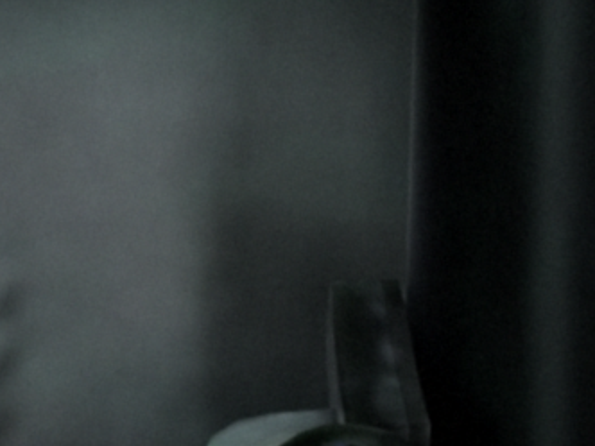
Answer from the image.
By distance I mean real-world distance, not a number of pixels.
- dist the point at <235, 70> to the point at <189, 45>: 7 mm
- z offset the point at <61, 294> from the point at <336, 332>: 40 mm
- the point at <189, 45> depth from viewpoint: 202 mm
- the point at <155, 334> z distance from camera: 195 mm
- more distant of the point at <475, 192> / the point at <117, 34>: the point at <117, 34>
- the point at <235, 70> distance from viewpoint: 202 mm
